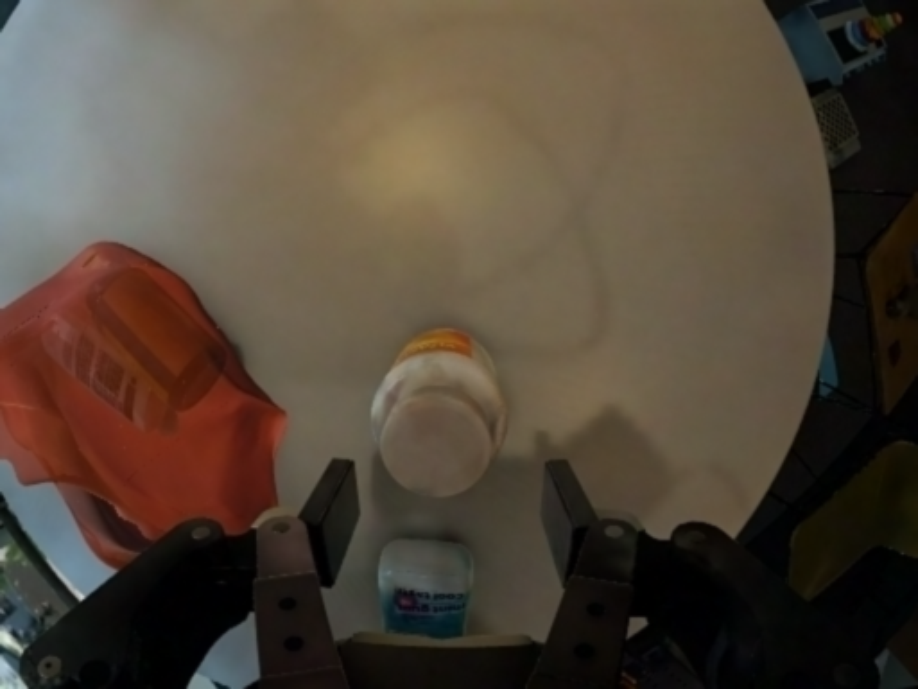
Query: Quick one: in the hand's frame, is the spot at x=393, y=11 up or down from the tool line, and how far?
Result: Shift 0.226 m up to line up.
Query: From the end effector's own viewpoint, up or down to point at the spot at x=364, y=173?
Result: Up from the camera's view.
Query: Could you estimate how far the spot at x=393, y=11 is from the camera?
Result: About 0.192 m.
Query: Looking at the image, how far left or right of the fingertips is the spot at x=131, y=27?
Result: Roughly 0.244 m to the left for the spot at x=131, y=27.
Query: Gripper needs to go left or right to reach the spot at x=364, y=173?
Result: Left, as far as I can tell.
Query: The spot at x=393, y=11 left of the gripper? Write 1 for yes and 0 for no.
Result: 1
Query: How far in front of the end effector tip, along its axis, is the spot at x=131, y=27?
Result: 0.101 m or so.
